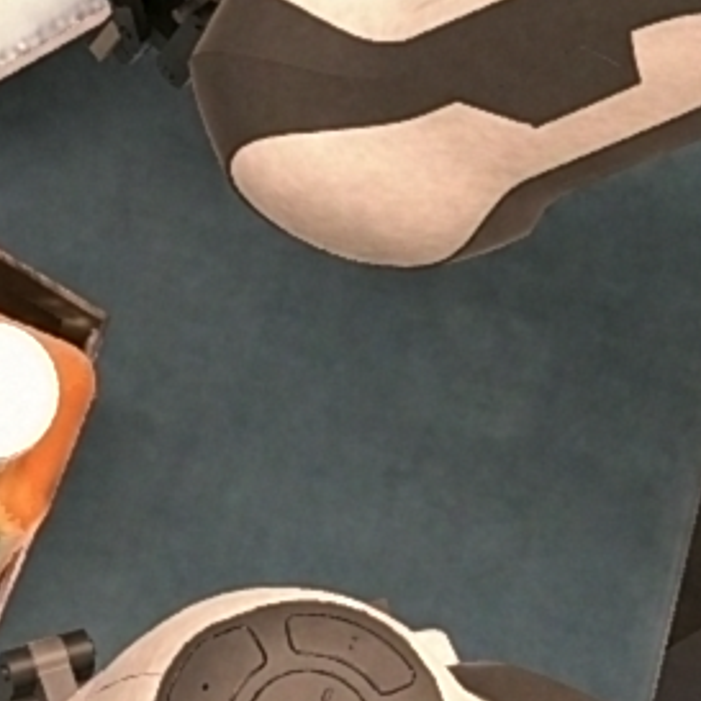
<question>Distance of the spot at pixel (240, 168) from the lens? In feet, please. Roughly is fine.</question>
<answer>6 feet.</answer>
<question>Estimate how far from the lens the spot at pixel (358, 545) is. In feet, please. Roughly is fine.</question>
<answer>7 feet.</answer>
<question>Give me the range from the camera to the spot at pixel (80, 491). In feet, please. Roughly is fine.</question>
<answer>7 feet.</answer>
<question>What's the range from the camera to the spot at pixel (121, 573)? In feet, please. Roughly is fine.</question>
<answer>7 feet.</answer>
<question>Report the depth value at the spot at pixel (178, 14). In feet, please. Roughly is fine.</question>
<answer>6 feet.</answer>
<question>Tell me how far into the scene the spot at pixel (612, 232) sits, measured from the camera. In feet, please. Roughly is fine.</question>
<answer>7 feet.</answer>
